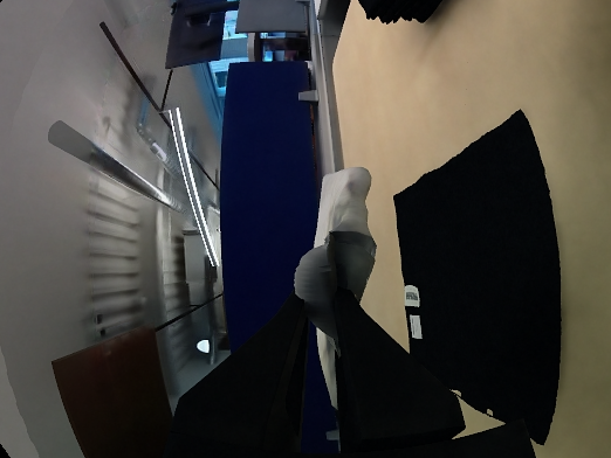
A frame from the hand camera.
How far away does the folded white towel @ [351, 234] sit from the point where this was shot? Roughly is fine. 0.09 m
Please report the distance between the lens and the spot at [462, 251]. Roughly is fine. 0.28 m
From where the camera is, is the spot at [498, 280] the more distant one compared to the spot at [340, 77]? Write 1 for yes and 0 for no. 0
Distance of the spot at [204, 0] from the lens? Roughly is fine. 1.23 m
